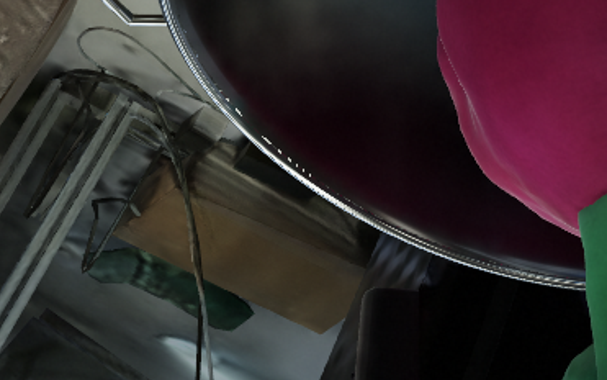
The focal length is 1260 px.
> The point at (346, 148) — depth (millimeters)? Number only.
205
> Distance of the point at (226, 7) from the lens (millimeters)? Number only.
189
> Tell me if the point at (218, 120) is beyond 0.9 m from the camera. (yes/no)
Yes.
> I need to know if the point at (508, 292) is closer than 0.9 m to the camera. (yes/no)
No.
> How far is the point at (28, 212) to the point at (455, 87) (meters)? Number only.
1.602
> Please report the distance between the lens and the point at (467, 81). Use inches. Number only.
6.5
